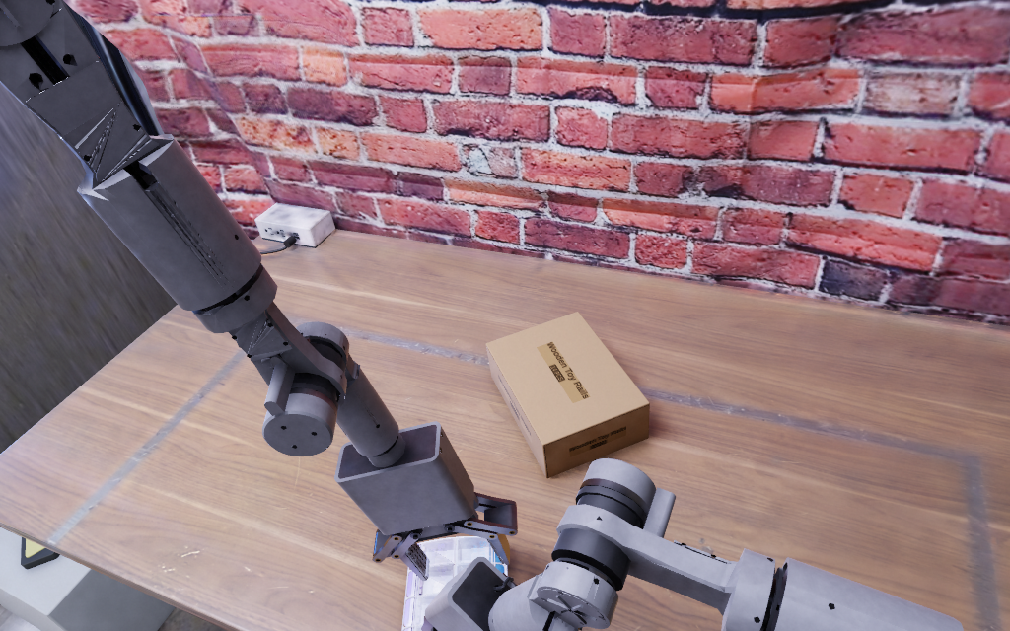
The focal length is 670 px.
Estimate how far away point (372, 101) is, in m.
1.117
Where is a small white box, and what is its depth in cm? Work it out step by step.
Position in the image: (307, 232)
Endpoints: (255, 219), (333, 231)
Apparent span = √((333 − 255)² + (231 − 219)²) = 79 px
Actual span ≈ 15.6 cm
Depth = focal length × actual span / apparent span = 670 × 15.6 / 79 = 132.3 cm
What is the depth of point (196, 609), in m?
0.765
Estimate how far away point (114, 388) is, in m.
1.073
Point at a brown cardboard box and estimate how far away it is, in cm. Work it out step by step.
Position in the image: (583, 406)
Endpoints: (515, 418), (618, 363)
Apparent span = √((618 − 515)² + (418 − 363)²) = 117 px
Actual span ≈ 15.6 cm
Depth = focal length × actual span / apparent span = 670 × 15.6 / 117 = 89.3 cm
